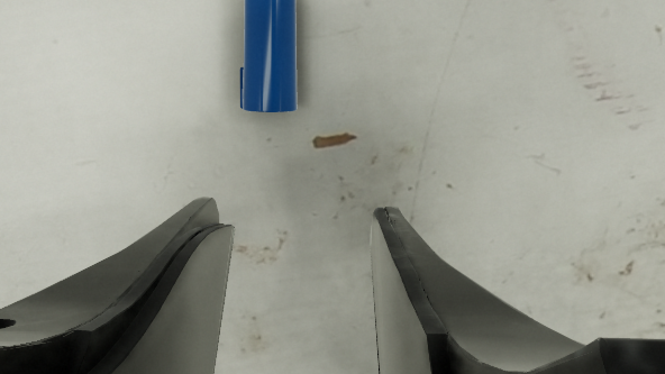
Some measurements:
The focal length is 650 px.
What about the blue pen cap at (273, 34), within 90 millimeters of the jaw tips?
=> Yes
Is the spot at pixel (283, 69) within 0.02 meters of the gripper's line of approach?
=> Yes
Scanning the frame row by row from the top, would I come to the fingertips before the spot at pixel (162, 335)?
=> Yes
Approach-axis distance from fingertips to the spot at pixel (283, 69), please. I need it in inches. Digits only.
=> 1.9
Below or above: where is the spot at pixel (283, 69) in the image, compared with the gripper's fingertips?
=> Above
